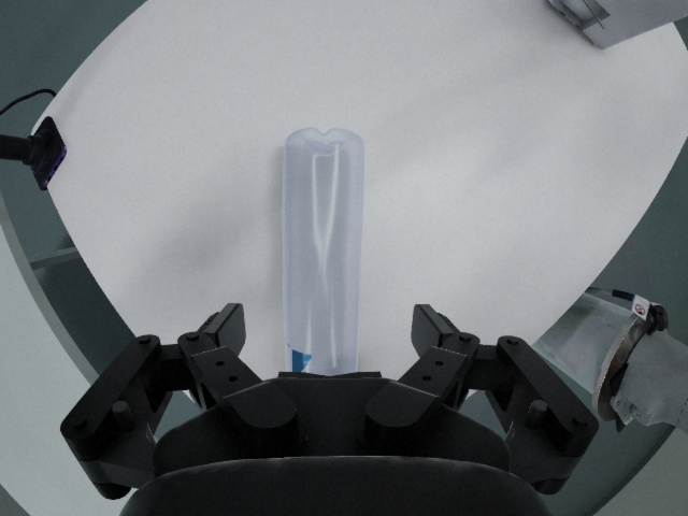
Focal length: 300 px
- I need the depth offset of point (330, 38) relative to the clear plastic bottle seen at (335, 186), please.
- 1.4 inches more distance.
- Range to point (254, 301)?
- Point (254, 301) sits about 10.7 inches away.
- Checking: how far is point (554, 98) from my camera right now?
- Close to 10.0 inches.
- What's the distance from my viewpoint to point (477, 197)?
- 10.5 inches from the camera.
- distance from camera to point (577, 434)?
- Roughly 1.9 inches.
- Check which of point (603, 278) and point (285, 432) is farther from the camera.
- The more distant is point (603, 278).
- The clear plastic bottle seen at (335, 186) and point (603, 278): distance?
- Best guess: 64.2 inches.
